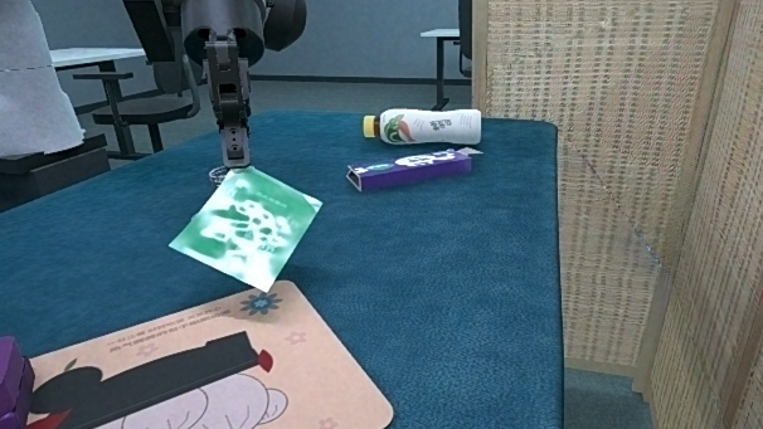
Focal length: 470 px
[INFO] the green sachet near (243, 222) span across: 9 cm
